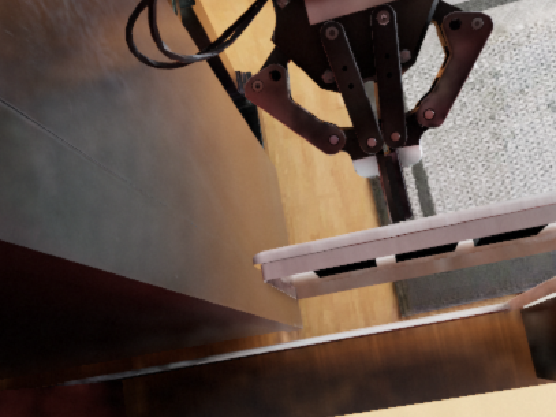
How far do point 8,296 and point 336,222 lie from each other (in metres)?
1.099

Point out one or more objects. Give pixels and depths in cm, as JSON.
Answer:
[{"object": "switch plate", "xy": [461, 230], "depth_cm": 33.3}]

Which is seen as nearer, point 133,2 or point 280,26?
point 280,26

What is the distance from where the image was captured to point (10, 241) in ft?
1.194

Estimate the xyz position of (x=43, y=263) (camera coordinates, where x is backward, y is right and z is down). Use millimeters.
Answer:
(-426, -144, 33)

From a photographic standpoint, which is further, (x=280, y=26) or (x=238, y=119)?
(x=238, y=119)

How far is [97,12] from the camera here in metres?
0.580

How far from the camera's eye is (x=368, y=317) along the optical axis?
5.049 feet

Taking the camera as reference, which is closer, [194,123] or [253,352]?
[194,123]

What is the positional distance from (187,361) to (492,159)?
787 millimetres

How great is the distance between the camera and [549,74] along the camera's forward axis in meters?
1.573

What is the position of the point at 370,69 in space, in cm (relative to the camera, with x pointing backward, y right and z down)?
(-35.9, 4.6, -6.9)

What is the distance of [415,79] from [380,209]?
1.008 ft

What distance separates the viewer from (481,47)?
1.147 ft

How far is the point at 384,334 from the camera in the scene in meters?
1.526

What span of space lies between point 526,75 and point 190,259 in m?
1.123

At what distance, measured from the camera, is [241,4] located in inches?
68.68

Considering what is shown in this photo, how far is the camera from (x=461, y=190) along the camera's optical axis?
1553mm
